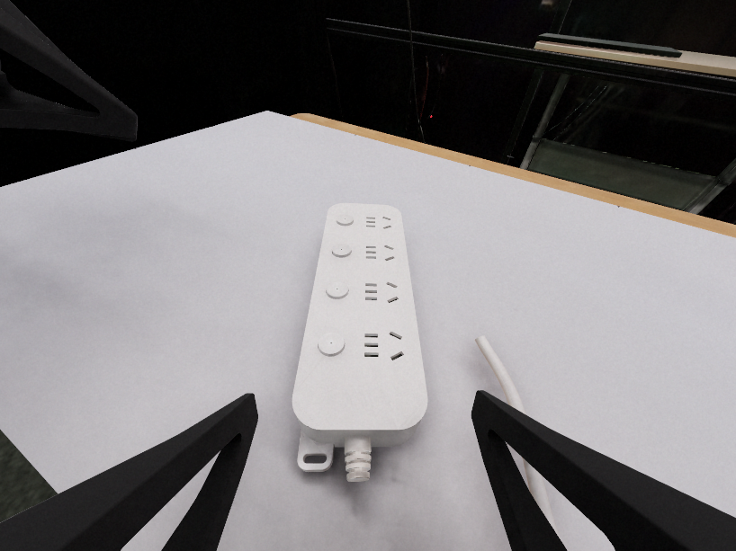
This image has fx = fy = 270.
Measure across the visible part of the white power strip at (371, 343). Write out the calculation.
Real size ~ 6.8 cm
Opposite edges: (305, 331), (421, 353)
Size in pixels = sqrt((421 - 305)**2 + (353 - 331)**2) = 118 px
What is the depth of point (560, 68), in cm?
84.2
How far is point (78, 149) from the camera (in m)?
0.997
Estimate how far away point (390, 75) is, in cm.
128.6
